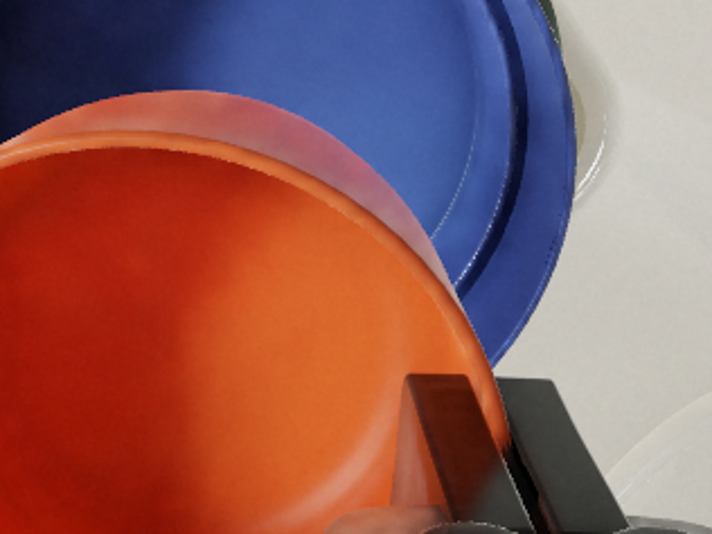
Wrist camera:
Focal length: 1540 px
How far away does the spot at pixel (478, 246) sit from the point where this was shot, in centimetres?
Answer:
27.3 cm
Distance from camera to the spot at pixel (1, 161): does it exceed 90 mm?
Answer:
yes
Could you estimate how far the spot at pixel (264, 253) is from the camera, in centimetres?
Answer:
19.2 cm
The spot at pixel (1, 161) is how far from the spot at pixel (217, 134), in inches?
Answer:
0.8 in
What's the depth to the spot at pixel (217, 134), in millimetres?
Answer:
147 mm
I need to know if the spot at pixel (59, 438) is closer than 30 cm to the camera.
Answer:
yes
